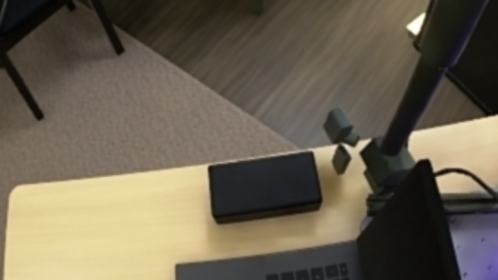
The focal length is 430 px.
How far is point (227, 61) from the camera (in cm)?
161.5
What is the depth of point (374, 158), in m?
0.49
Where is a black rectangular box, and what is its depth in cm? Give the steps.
Pixel: (260, 186)
Edges: (209, 195), (319, 180)
Span in the image = √((319 − 209)² + (195 − 180)²) = 111 px
Actual span ≈ 14.5 cm
Depth = focal length × actual span ÷ span in the image = 430 × 14.5 ÷ 111 = 56.2 cm
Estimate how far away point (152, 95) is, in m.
1.57
